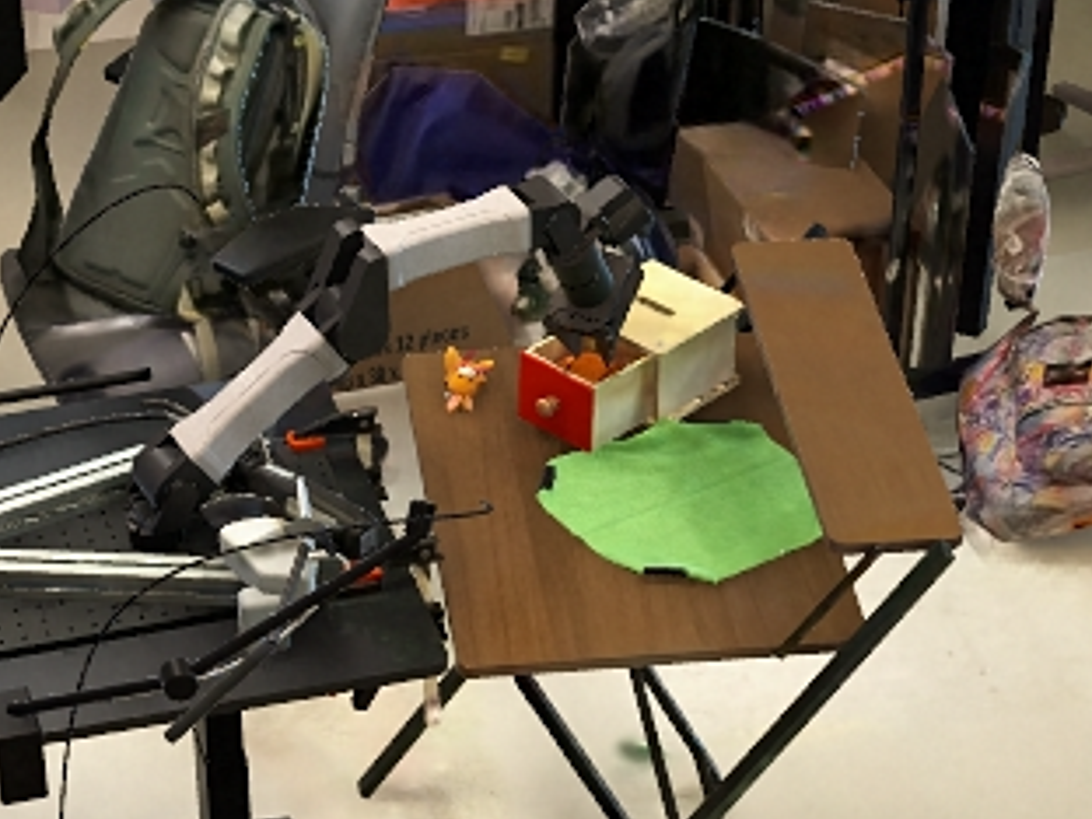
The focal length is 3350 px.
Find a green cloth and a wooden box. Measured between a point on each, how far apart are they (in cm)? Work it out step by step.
Green cloth: at (715, 484), depth: about 383.8 cm
Wooden box: at (673, 327), depth: about 390.8 cm
Difference across the image: about 19.3 cm
Depth difference = 390.8 - 383.8 = 7.0 cm
Straight-line distance = sqrt(difference across the image^2 + depth difference^2) = sqrt(19.3^2 + 7.0^2) = 20.5 cm
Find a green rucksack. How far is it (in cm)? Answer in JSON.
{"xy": [194, 78], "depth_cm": 449.2}
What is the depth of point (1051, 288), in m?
5.57
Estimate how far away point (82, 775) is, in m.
4.57
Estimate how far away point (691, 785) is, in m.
4.54
